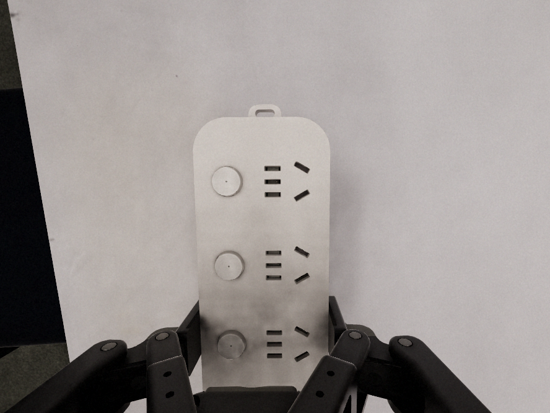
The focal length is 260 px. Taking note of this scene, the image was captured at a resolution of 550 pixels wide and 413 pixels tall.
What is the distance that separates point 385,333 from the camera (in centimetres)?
23.8

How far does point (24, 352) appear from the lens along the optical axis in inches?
41.17

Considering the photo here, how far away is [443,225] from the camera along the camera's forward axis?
0.22 meters

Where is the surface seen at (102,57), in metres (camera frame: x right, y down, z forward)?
(-0.148, -0.130, 0.234)

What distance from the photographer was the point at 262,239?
0.420 ft

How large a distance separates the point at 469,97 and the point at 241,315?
9.90 inches

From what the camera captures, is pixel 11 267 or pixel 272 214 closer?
pixel 272 214

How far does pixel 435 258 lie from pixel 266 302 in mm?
181

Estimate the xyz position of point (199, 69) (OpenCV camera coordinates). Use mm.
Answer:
(-63, -119, 229)

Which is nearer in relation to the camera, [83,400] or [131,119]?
[83,400]

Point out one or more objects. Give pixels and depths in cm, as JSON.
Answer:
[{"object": "white power strip", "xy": [260, 294], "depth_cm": 13.0}]

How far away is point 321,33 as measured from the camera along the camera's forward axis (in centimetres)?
21.7

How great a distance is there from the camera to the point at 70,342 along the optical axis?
264 millimetres

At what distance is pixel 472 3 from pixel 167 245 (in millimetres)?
337

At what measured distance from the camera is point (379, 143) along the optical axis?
222mm

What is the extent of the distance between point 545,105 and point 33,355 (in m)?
1.57

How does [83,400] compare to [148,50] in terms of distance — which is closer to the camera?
[83,400]

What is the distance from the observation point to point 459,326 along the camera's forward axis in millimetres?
231
